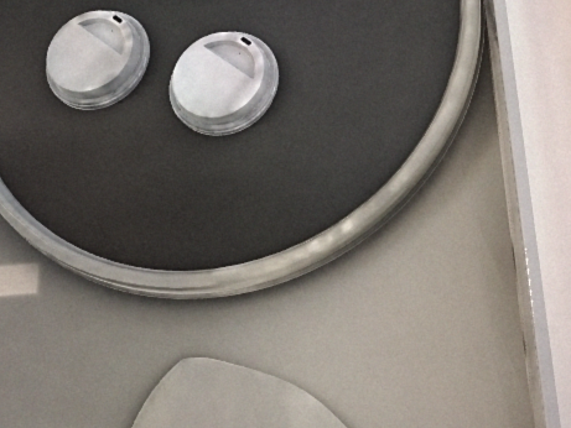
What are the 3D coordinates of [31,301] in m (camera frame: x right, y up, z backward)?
(-0.201, -0.069, -0.645)

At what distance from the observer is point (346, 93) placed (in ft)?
1.99

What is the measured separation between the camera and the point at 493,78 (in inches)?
23.67

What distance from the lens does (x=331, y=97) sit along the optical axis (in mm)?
608

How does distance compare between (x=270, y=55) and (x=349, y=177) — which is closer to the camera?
(x=349, y=177)

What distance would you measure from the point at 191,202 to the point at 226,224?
35 mm

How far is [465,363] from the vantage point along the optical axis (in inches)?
21.58

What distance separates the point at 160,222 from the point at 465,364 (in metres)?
0.25

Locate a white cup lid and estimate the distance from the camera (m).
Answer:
(232,88), 0.611 m

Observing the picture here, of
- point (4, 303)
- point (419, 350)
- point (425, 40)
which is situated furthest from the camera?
point (4, 303)

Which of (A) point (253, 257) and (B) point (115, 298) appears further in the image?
(B) point (115, 298)

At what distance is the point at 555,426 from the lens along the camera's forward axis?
1.398ft

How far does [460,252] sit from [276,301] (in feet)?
0.47

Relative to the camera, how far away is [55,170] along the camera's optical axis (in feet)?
2.13

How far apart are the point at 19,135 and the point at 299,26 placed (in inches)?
9.84

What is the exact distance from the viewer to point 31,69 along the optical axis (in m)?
0.69

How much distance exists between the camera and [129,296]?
62.6 centimetres

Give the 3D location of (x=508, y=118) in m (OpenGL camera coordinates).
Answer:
(0.142, 0.061, -0.484)
